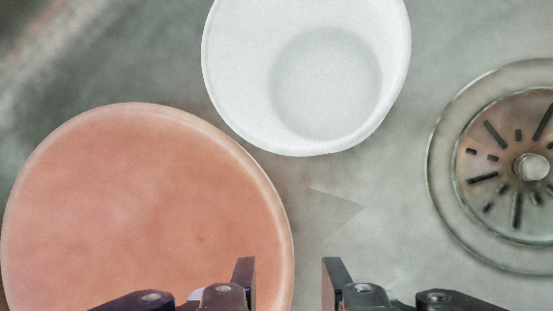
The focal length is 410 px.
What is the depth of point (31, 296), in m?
0.213
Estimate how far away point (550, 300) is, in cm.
22.1
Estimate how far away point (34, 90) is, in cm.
27.9
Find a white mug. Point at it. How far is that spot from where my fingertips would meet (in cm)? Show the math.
Where the fingertips would meet: at (290, 284), depth ≈ 15.7 cm
White mug: at (281, 63), depth ≈ 23.7 cm
Forward = object depth − fingertip depth = 23.7 − 15.7 = 8.0 cm
Right of the fingertips ≈ -0.2 cm
Down from the fingertips ≈ -10.5 cm
Straight-line distance = √(forward² + right² + down²) = √(8.0² + (-0.2)² + (-10.5)²) = 13.2 cm
